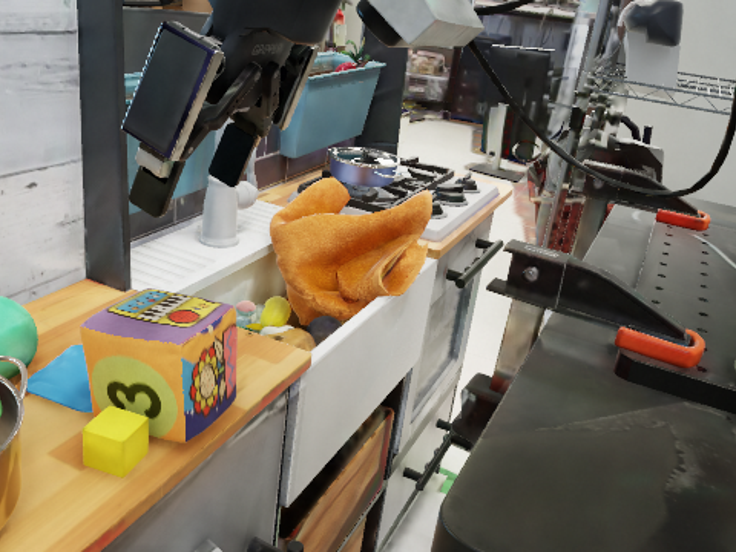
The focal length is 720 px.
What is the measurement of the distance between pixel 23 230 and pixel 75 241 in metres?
0.065

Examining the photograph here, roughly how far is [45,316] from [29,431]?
0.551ft

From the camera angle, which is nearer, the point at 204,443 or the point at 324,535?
the point at 204,443

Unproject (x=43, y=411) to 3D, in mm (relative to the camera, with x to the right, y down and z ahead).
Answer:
(-225, 94, 491)

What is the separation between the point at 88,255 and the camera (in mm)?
681

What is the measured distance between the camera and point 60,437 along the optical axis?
18.42 inches

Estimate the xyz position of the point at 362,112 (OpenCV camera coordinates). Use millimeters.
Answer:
(-9, -267, 1188)

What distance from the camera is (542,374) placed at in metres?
0.361

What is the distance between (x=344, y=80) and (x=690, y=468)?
864 millimetres

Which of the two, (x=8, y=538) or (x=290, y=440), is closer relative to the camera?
(x=8, y=538)

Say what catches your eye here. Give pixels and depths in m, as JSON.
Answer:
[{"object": "small steel pan", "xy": [347, 177], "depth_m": 0.980}, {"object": "colourful fabric toy cube", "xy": [195, 353], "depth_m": 0.459}, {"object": "orange towel", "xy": [336, 246], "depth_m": 0.805}, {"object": "yellow cube", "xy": [101, 440], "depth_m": 0.433}]

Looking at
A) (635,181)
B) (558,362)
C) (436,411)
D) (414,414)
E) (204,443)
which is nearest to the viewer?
(558,362)

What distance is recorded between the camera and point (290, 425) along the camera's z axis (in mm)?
635

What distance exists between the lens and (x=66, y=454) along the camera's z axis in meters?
0.454

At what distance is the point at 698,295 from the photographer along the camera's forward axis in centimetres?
45.8

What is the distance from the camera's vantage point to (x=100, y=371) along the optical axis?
0.466 meters

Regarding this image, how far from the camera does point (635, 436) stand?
0.321 m

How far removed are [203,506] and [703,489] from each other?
0.365 meters
